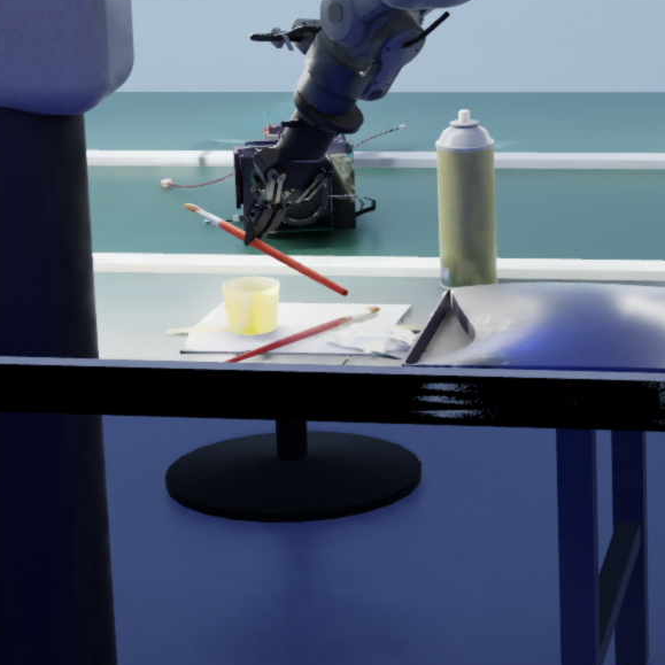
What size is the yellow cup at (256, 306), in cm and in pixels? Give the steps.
Real span ≈ 5.5 cm
Opposite edges: (225, 306), (277, 306)
Span in pixels = 277 - 225 = 52 px
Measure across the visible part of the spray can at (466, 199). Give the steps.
Real span ≈ 6.2 cm
Opposite edges: (437, 200), (494, 199)
Span in pixels = sqrt((494 - 437)^2 + (200 - 199)^2) = 57 px
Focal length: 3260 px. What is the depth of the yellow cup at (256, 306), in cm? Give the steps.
Depth = focal length * real span / span in pixels = 3260 * 5.5 / 52 = 344.8 cm
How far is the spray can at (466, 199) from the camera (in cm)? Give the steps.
Depth = focal length * real span / span in pixels = 3260 * 6.2 / 57 = 354.6 cm
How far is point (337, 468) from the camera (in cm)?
502.3
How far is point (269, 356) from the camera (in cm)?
337.2
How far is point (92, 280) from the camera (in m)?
3.104
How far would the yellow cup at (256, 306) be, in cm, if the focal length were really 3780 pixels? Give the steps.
Depth = focal length * real span / span in pixels = 3780 * 5.5 / 52 = 399.8 cm
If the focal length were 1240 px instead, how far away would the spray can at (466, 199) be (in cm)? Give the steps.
Depth = focal length * real span / span in pixels = 1240 * 6.2 / 57 = 134.9 cm
